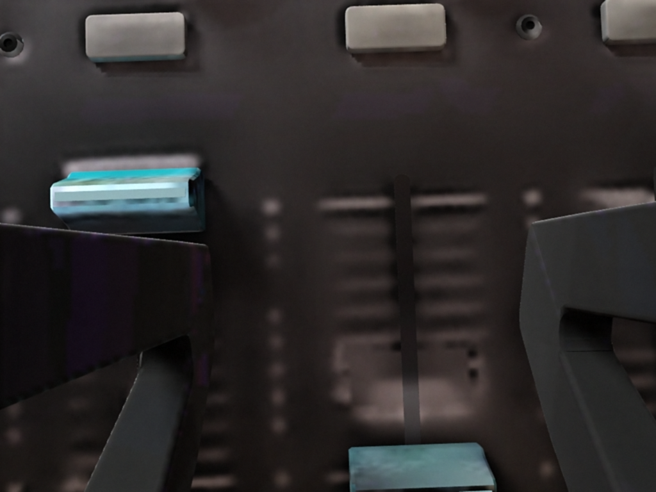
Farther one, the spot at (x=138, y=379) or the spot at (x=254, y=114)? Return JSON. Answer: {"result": "spot at (x=254, y=114)"}
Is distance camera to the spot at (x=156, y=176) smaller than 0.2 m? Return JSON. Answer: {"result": true}
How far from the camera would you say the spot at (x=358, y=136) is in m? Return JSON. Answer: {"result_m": 0.115}
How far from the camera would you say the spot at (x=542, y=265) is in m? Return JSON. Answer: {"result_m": 0.081}
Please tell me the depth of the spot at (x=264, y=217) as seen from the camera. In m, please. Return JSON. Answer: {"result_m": 0.114}
